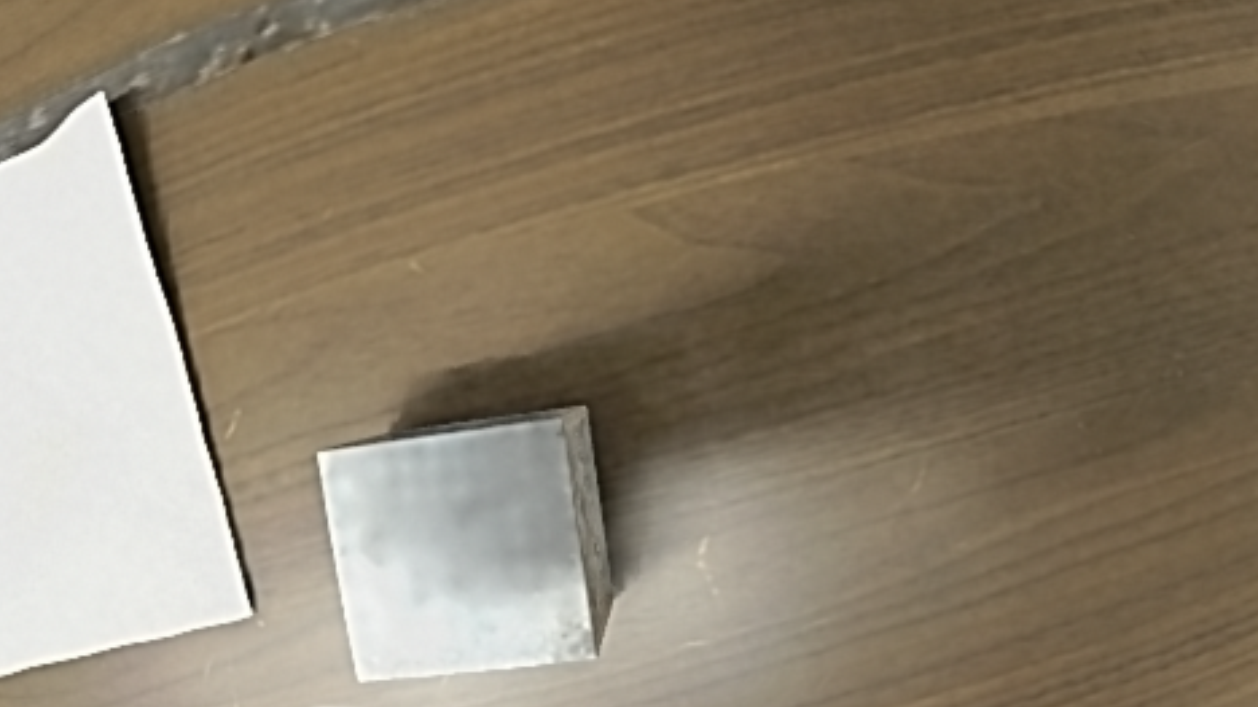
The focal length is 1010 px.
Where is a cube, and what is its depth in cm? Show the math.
Position in the image: (460, 525)
Edge pixels: (451, 425), (485, 668)
Size in the image = sqrt((485 - 451)**2 + (668 - 425)**2) = 245 px
Physical size ~ 5.2 cm
Distance from the camera = focal length * physical size / size in the image = 1010 * 5.2 / 245 = 21.4 cm
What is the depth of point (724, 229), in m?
0.250
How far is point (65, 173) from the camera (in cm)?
24.0
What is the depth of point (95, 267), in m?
0.245
